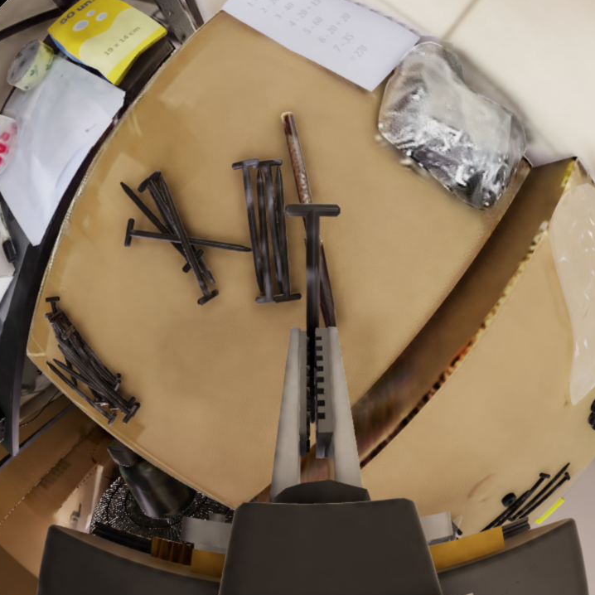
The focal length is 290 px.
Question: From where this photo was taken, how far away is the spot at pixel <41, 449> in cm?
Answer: ~65.0 centimetres

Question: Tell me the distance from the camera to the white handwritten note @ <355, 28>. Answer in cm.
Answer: ~15.0 centimetres

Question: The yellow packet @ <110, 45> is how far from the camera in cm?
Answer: ~20.8 centimetres

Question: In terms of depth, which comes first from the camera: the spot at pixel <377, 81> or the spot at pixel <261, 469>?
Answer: the spot at pixel <377, 81>

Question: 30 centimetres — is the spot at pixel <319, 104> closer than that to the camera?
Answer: yes

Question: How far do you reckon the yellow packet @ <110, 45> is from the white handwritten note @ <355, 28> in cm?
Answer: ~29.5 centimetres

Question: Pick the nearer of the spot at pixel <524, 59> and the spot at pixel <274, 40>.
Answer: the spot at pixel <524, 59>

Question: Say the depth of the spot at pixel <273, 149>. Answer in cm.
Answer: ~17.7 centimetres

